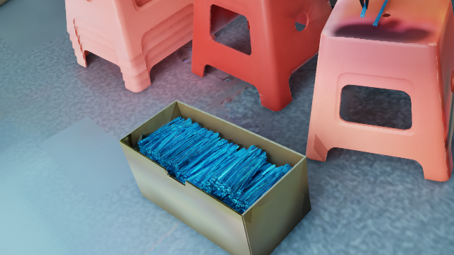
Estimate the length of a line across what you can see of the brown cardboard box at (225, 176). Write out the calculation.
Physical size ≈ 39.3 cm
Edges: (144, 122), (297, 224)
Apparent size = √((297 - 144)² + (224 - 122)²) = 184 px
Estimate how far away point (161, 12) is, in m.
1.89
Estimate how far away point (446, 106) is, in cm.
143.3
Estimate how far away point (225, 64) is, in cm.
182.7
